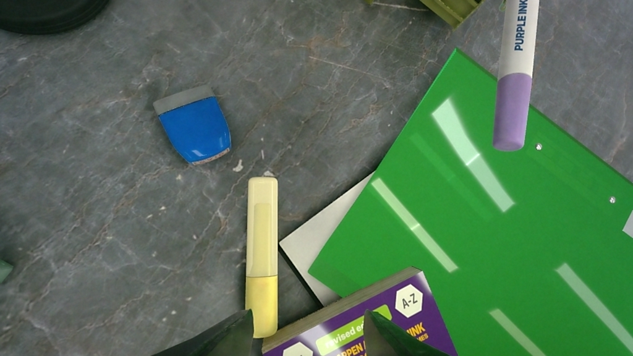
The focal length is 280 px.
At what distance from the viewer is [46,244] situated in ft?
0.654

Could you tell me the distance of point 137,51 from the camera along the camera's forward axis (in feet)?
0.761

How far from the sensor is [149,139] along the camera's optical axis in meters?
0.223

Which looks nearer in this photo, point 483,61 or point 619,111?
point 483,61

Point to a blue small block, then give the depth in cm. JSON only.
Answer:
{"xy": [195, 139], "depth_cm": 20.8}

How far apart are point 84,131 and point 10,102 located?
0.054 meters

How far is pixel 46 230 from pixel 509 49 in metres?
0.302

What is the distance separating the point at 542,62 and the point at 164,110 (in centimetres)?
39.2

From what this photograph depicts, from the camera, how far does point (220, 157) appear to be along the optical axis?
232mm

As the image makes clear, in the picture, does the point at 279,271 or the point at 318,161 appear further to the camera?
the point at 318,161

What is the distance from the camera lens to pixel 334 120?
0.844 ft

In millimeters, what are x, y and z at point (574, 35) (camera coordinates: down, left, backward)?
(-169, -307, -335)

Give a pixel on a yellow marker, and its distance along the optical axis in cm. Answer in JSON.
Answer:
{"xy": [262, 264], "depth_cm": 21.0}

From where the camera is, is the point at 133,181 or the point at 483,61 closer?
the point at 133,181

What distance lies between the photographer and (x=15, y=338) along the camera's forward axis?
188mm

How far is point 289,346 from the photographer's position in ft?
0.638

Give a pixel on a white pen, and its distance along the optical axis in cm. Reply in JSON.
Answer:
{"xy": [522, 33], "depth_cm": 12.1}

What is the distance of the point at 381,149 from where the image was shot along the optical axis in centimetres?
26.2

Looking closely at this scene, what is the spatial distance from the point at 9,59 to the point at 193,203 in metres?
0.173

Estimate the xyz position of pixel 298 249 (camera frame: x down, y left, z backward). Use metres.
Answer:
(0.058, 0.015, -0.228)
